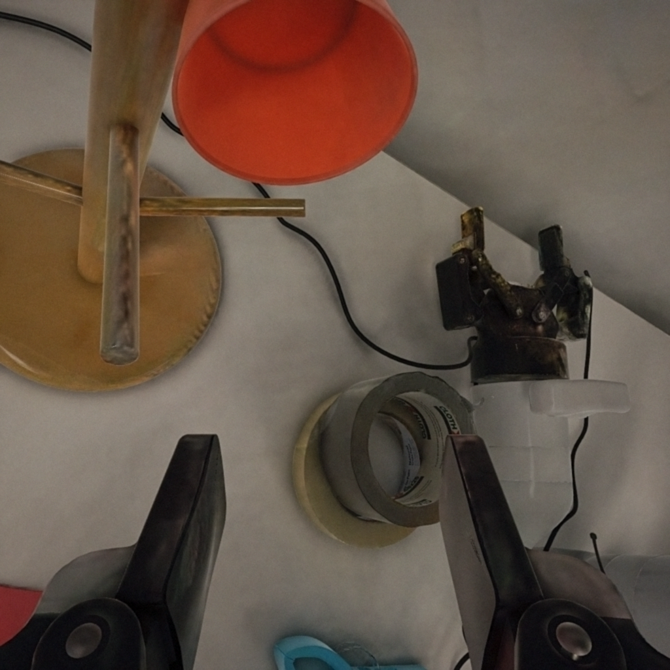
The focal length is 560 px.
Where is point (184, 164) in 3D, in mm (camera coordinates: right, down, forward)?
(-112, -127, 416)

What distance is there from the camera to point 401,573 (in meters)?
0.436

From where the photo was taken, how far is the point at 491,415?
44.7 centimetres

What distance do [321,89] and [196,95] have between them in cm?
4.0

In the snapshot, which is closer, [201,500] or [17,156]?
[201,500]

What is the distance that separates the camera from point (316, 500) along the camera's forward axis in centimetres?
39.2

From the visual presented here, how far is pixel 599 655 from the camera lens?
0.065 meters

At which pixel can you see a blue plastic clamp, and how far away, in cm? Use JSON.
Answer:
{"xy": [297, 642], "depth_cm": 38.0}

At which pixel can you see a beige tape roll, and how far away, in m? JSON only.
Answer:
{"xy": [320, 504], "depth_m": 0.393}

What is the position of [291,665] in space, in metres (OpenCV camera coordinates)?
(-0.029, 0.218, 0.367)

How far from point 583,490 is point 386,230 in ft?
1.018

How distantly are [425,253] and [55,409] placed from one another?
1.046 ft

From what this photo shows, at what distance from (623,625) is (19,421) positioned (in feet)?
1.170

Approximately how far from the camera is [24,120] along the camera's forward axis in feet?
1.225

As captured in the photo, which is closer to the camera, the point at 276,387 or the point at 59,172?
the point at 59,172

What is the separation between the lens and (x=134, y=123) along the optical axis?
178 mm

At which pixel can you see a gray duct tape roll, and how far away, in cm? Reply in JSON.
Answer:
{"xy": [352, 436], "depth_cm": 35.7}

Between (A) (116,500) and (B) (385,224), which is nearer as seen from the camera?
(A) (116,500)

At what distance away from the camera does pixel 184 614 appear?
0.082 metres

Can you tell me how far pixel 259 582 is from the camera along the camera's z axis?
0.389 metres
